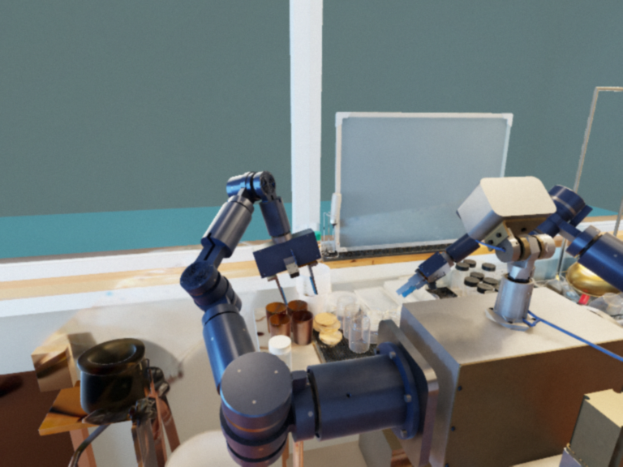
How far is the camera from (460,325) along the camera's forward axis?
1.827 feet

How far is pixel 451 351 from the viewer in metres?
0.50

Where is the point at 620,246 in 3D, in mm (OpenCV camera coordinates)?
(600, 26, 714)

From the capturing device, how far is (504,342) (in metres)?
0.52

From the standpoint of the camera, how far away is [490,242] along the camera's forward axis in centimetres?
54.7

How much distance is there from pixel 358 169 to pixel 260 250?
622mm

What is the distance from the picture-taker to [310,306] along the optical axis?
4.061 feet

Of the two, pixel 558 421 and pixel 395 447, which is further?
pixel 395 447

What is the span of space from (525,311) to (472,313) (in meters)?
0.07

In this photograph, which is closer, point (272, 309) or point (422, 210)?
point (272, 309)

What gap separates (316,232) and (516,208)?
0.87 meters

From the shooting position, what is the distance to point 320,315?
119.1cm

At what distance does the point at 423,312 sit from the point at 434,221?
3.206 feet

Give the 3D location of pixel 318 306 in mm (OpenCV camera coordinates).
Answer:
(23, 245, 1240)

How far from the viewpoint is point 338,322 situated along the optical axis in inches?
46.76

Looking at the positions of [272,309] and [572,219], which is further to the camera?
[272,309]

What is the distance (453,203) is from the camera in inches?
58.92
